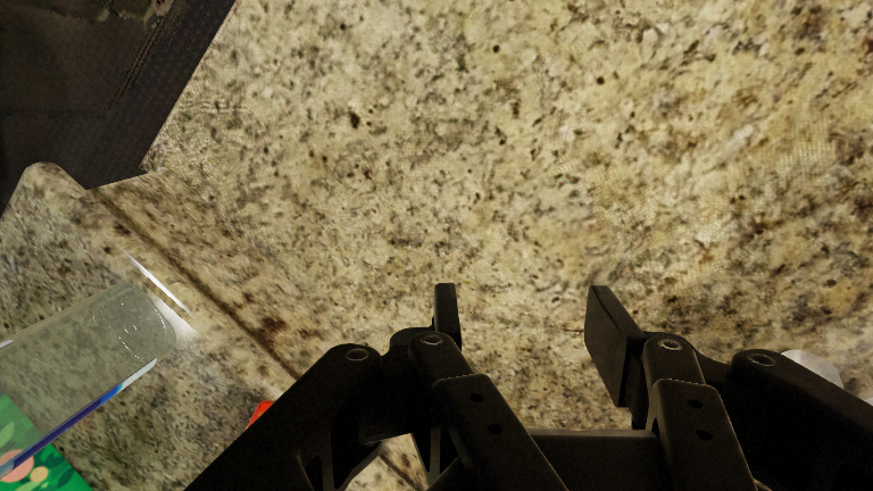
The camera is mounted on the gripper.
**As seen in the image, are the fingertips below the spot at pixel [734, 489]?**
no

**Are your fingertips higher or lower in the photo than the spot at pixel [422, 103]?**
lower

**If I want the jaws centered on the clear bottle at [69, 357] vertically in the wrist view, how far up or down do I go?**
down: 3.1 inches

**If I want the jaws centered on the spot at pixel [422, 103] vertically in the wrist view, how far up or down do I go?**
up: 2.2 inches

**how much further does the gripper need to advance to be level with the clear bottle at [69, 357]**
3.8 inches

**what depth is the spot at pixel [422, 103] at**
14.8 inches

